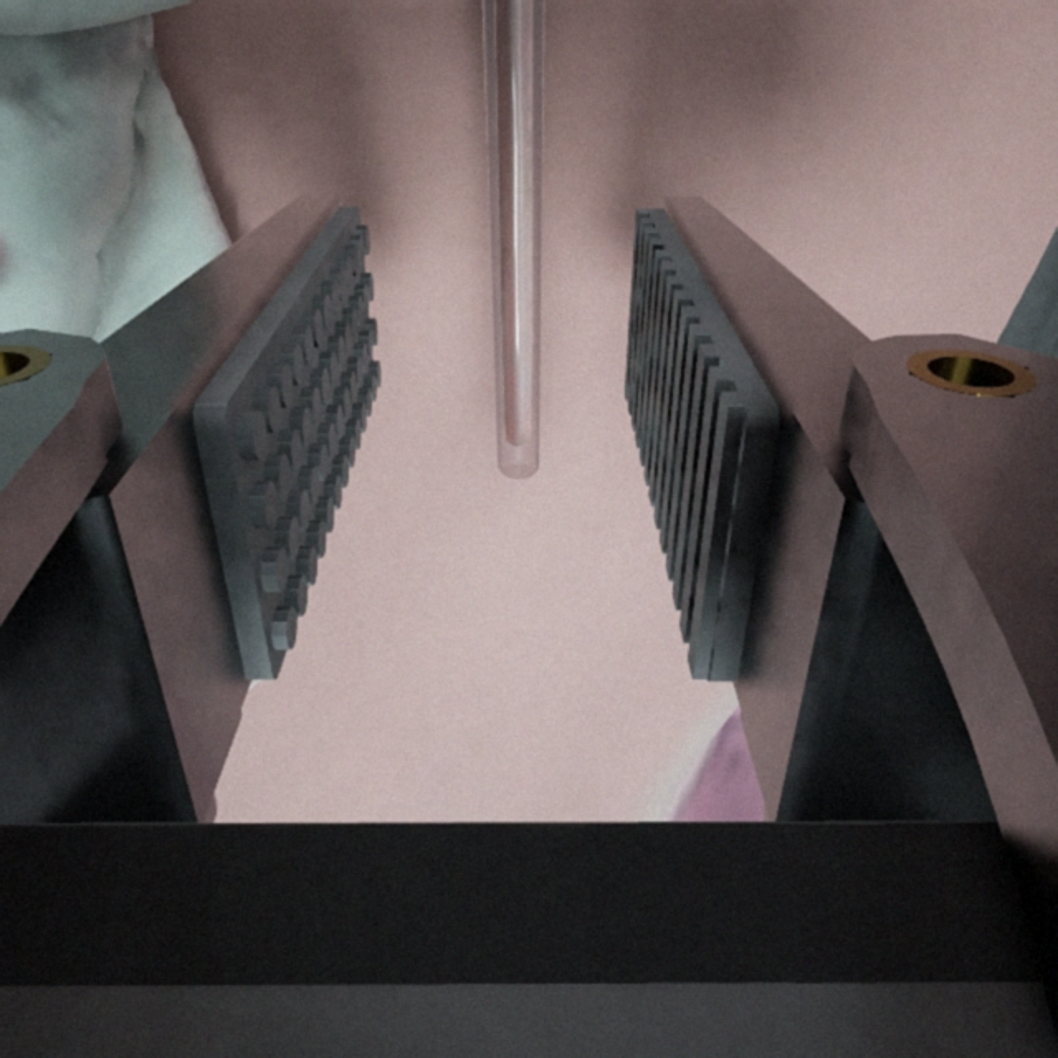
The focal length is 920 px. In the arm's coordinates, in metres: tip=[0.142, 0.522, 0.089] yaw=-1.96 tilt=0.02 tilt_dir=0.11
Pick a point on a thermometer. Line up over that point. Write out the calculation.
Thermometer: pixel (505, 32)
Spot straight below the gripper: (507, 249)
Gap right in the image ≈ 0.000 m
Gap up in the image ≈ 0.027 m
Image right, in the arm's axes = (cos(yaw), sin(yaw)) = (cos(-1.96), sin(-1.96)) = (-0.379, -0.925)
Image up, in the arm's axes = (-sin(yaw), cos(yaw)) = (0.925, -0.379)
Move = gap right × image right + gap up × image up = 0.000 × (-0.379, -0.925) + 0.027 × (0.925, -0.379) = (0.025, -0.010) m
Target = tip + move = (0.142, 0.522) + (0.025, -0.010) = (0.167, 0.512) m
Distance to move = √(0.025² + (-0.010)²) = 0.027 m
Already lined up (within 0.02 m)? 0.027 ≥ 0.02, so no
